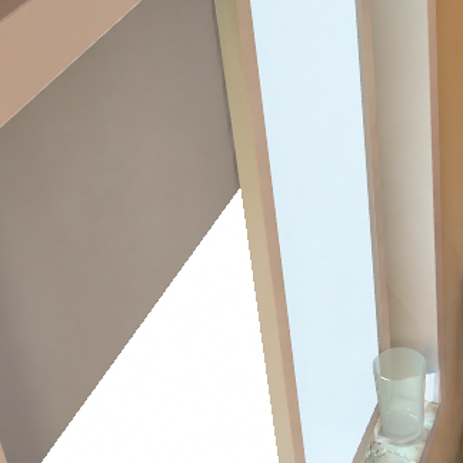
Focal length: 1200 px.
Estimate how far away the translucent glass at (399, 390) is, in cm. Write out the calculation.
Physical span ≈ 12.6 cm
Edge pixels: (399, 347), (399, 441)
Span in the image = 441 - 347 = 94 px
Distance = focal length · physical span / span in the image = 1200 · 12.6 / 94 = 160.9 cm
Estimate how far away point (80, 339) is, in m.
0.841
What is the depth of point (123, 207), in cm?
87.9
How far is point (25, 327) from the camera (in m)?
0.769
